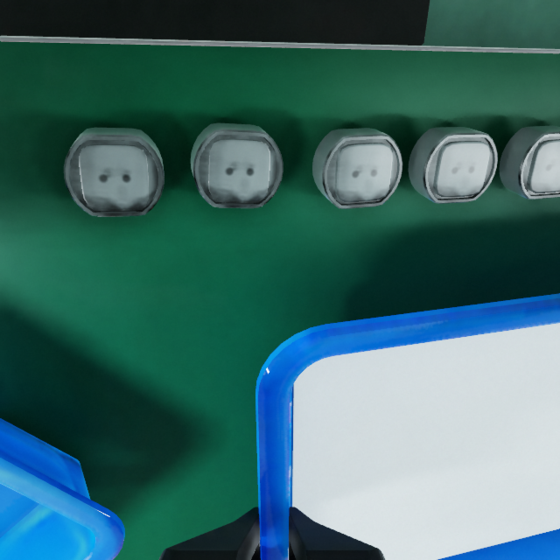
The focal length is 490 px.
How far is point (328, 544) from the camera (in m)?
0.128
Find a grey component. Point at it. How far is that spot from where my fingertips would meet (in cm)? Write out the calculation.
Where the fingertips would meet: pixel (274, 523), depth ≈ 19.3 cm
Grey component: pixel (337, 162), depth ≈ 15.7 cm
Ahead = object depth − fingertip depth = 15.7 − 19.3 = -3.6 cm
Right of the fingertips ≈ 2.0 cm
Down from the fingertips ≈ -13.3 cm
Distance = √(ahead² + right² + down²) = √((-3.6)² + 2.0² + (-13.3)²) = 13.9 cm
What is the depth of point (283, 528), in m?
0.177
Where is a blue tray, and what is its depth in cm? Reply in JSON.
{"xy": [274, 422], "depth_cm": 15.2}
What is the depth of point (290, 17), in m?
0.623
